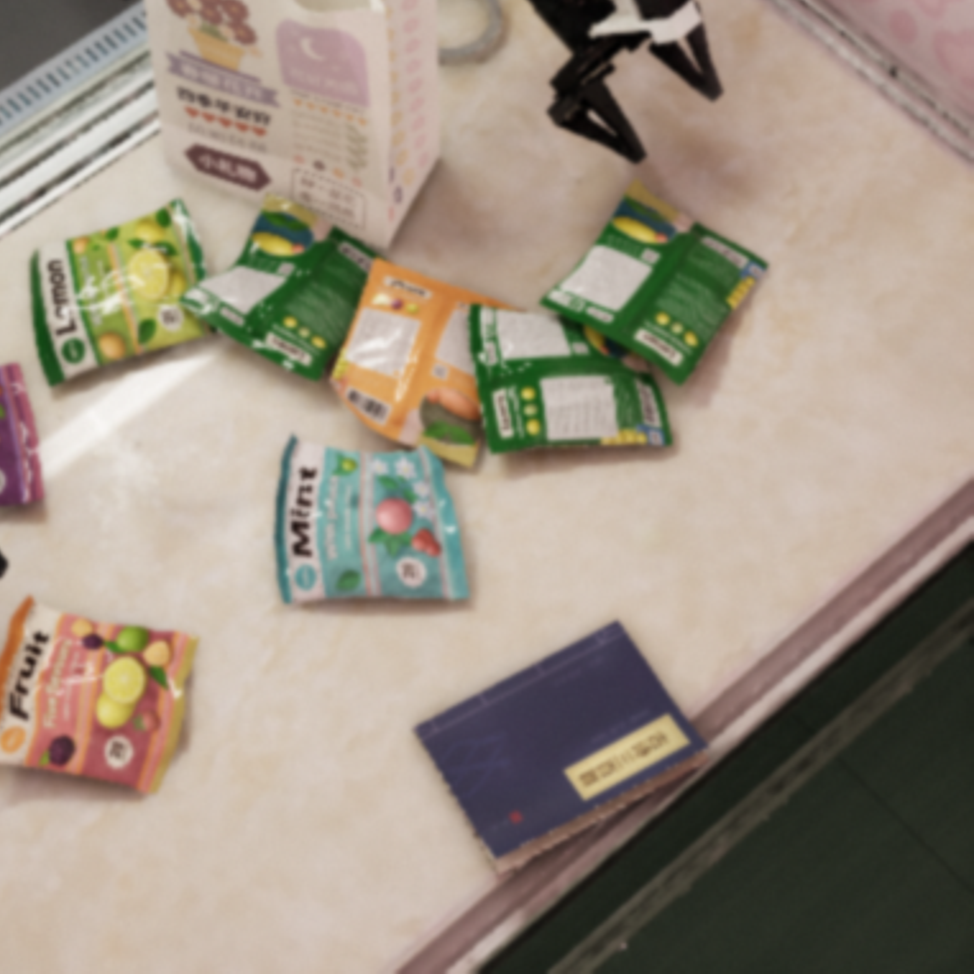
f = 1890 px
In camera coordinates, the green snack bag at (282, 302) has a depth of 5 feet.
